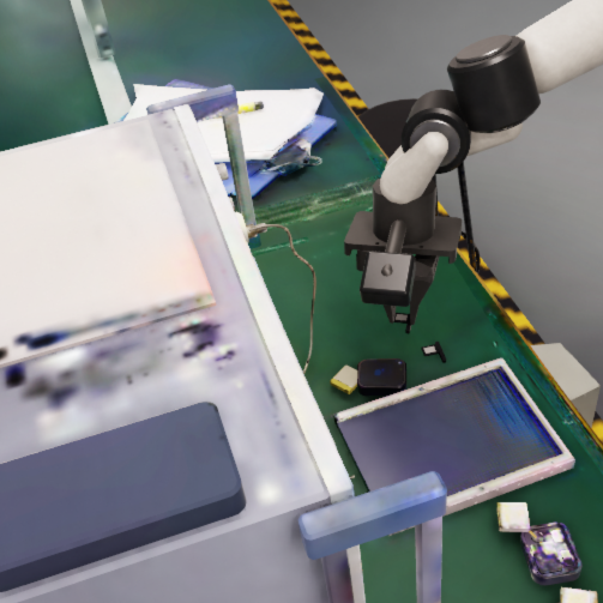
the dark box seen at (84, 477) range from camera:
42.9 centimetres
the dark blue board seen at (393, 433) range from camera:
79.1 centimetres
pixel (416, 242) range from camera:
77.2 centimetres
